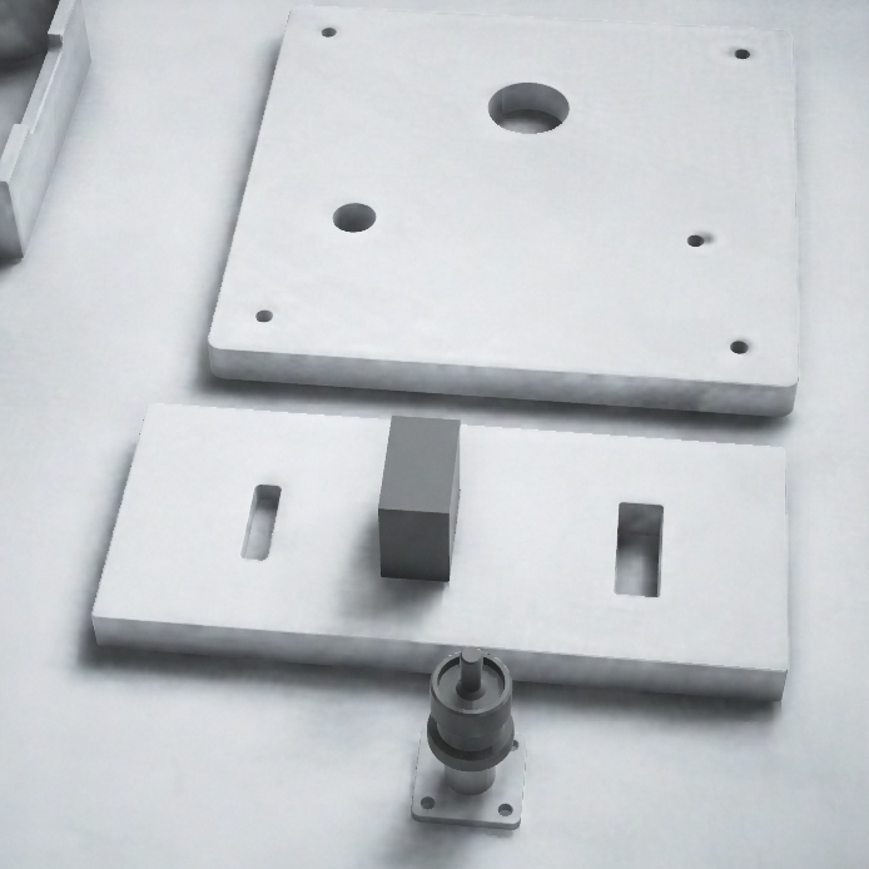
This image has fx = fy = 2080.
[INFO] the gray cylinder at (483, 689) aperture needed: 1.2 centimetres
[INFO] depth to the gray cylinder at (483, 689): 31.7 centimetres
